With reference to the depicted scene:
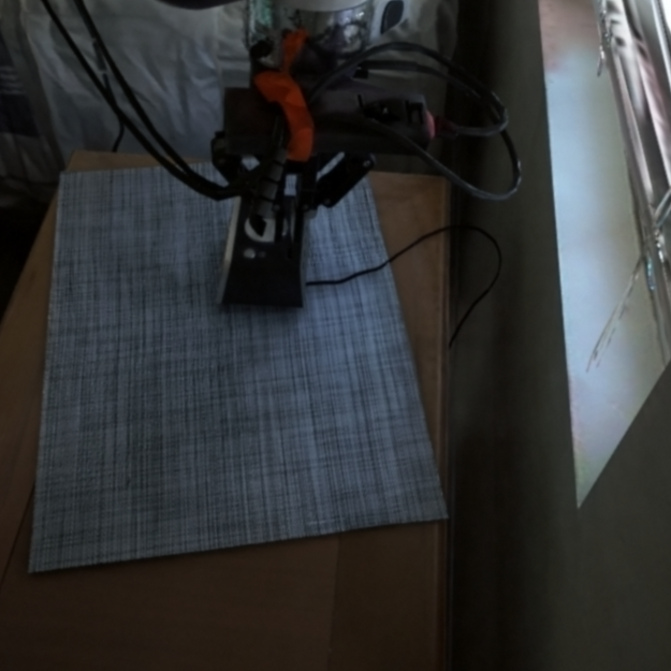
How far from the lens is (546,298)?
70.9cm

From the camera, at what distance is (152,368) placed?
2.428 feet

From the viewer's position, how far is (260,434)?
0.703 m

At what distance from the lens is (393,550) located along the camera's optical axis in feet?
2.113

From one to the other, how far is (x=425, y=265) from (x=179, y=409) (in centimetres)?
28.2

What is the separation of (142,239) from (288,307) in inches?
6.86

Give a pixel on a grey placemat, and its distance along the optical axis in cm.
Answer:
(279, 432), 70.4 cm

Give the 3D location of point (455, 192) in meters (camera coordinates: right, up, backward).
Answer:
(0.250, 0.297, -1.697)

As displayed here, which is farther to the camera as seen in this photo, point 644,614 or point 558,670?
point 558,670

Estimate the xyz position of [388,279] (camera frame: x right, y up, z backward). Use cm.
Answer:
(5.2, 5.5, -80.2)

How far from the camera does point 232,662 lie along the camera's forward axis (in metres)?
0.595

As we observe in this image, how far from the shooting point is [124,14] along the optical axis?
41.18 inches

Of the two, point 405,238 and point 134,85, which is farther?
point 134,85

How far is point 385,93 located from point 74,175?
46.8cm

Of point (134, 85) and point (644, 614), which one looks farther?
point (134, 85)

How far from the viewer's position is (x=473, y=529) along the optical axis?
1.029 m

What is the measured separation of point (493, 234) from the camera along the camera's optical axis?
1.097 metres

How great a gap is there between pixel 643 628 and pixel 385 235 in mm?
512
